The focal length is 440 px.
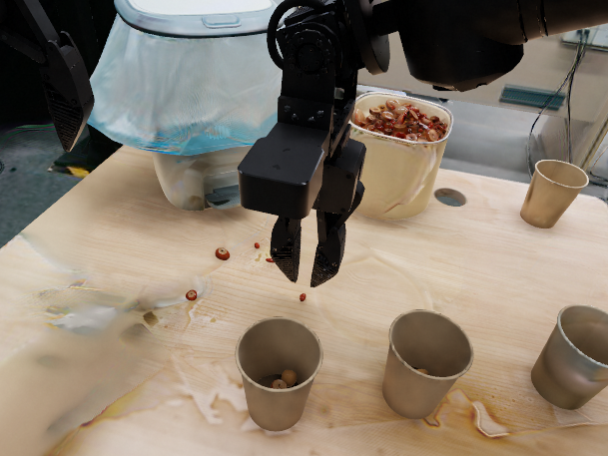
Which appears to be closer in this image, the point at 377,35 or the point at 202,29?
the point at 377,35

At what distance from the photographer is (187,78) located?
478mm

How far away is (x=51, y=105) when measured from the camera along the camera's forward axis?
34.7cm

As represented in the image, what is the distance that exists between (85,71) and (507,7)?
12.24 inches

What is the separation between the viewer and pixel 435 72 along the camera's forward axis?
287 mm

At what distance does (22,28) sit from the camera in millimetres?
318

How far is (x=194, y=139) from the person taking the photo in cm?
52.4

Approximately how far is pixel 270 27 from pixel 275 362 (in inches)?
11.42

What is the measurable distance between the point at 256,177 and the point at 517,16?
6.89 inches

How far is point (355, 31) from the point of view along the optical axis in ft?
0.930

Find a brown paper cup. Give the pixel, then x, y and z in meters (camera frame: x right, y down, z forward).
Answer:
[571,363], at (0.238, 0.121, 0.391)

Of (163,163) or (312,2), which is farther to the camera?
(163,163)

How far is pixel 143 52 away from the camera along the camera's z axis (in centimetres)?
46.6

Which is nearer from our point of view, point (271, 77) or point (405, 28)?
point (405, 28)

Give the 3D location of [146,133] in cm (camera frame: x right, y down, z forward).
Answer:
(-18.2, -10.9, 50.2)

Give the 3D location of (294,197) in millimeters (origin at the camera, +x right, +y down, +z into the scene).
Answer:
(-6, -19, 262)

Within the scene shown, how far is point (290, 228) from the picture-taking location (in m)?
0.432

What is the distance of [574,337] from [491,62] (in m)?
0.314
